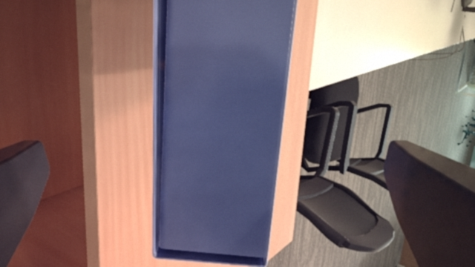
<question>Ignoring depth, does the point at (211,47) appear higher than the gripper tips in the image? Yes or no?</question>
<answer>Yes.</answer>
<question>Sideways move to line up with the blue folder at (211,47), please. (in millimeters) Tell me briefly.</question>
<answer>Something like 2 mm left.</answer>
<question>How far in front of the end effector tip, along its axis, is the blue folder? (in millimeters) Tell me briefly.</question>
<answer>Still 26 mm.</answer>
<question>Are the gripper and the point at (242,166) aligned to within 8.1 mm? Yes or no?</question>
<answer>no</answer>
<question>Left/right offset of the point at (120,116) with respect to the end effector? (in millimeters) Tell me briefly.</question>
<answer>98 mm left or so.</answer>
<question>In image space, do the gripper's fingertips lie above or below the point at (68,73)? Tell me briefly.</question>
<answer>The gripper's fingertips appear below the point at (68,73) in the image.</answer>
